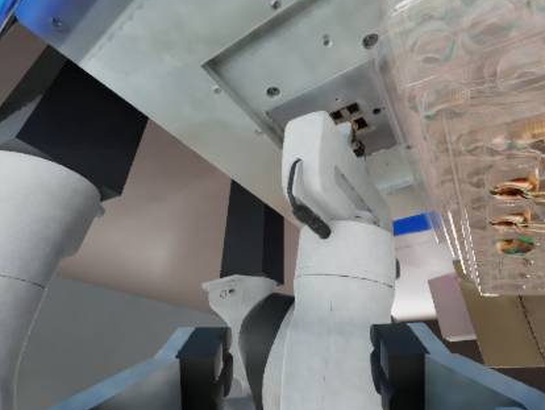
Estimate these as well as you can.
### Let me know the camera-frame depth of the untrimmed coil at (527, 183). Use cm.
12.6

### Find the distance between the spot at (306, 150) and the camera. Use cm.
21.3

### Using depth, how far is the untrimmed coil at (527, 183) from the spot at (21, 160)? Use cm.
49.0

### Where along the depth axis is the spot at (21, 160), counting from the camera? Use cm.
37.3

